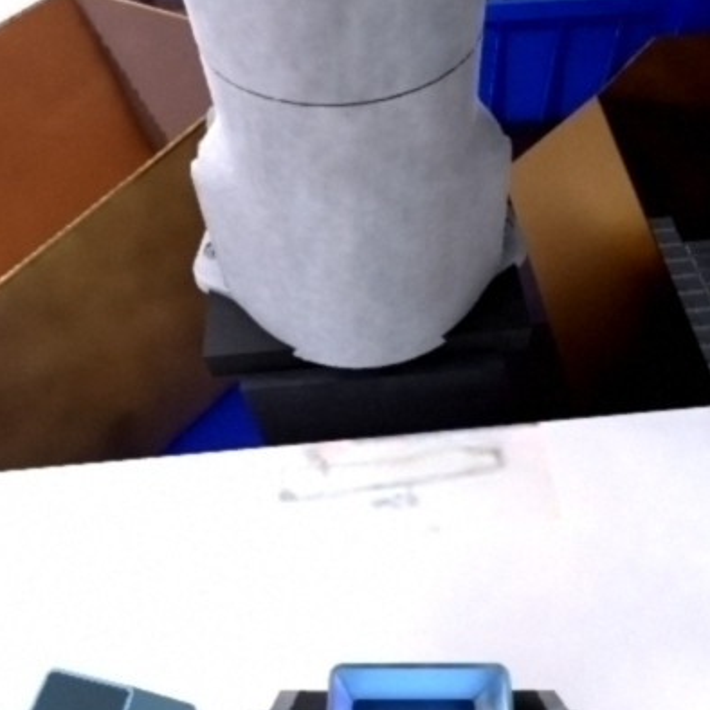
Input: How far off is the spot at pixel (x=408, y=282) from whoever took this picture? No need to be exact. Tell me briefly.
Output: Roughly 0.29 meters.
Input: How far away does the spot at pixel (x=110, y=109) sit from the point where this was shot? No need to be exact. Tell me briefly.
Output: Roughly 0.86 meters.
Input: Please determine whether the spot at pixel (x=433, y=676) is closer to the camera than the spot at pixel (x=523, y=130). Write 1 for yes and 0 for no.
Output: 1
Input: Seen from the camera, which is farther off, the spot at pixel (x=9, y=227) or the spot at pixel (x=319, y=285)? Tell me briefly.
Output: It would be the spot at pixel (x=9, y=227).
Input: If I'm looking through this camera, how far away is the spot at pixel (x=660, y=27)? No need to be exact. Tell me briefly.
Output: The camera is 1.28 meters from the spot at pixel (x=660, y=27).
